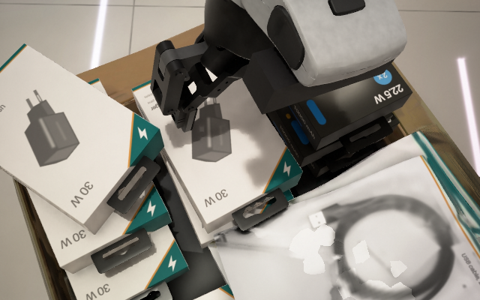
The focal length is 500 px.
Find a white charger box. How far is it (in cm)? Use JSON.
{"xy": [67, 115], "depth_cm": 41.9}
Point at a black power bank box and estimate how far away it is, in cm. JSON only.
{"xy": [318, 166], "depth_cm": 48.3}
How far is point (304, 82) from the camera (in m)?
0.259
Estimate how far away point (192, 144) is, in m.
0.452
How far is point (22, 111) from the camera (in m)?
0.419
